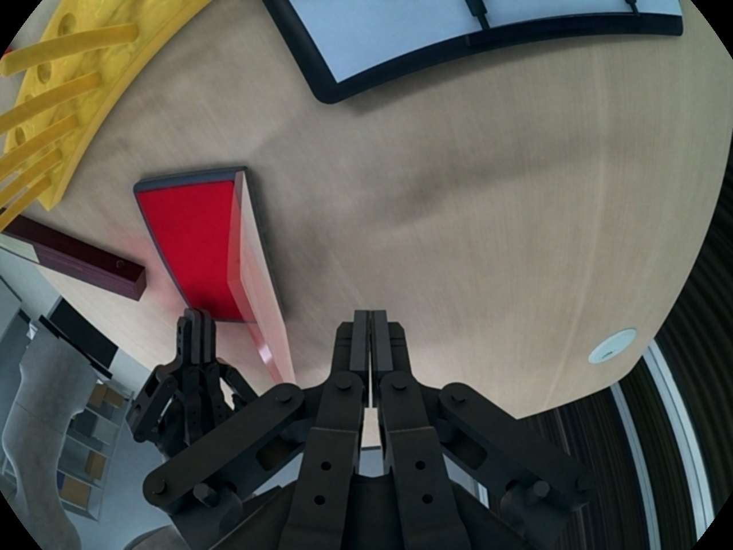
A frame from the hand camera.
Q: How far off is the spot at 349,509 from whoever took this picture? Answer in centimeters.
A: 5
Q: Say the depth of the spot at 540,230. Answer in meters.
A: 0.16
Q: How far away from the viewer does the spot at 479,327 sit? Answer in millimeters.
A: 230
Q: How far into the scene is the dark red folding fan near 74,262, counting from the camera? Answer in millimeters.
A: 155
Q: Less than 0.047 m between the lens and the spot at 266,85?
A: No.
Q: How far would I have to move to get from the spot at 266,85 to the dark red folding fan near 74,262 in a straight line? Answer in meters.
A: 0.21
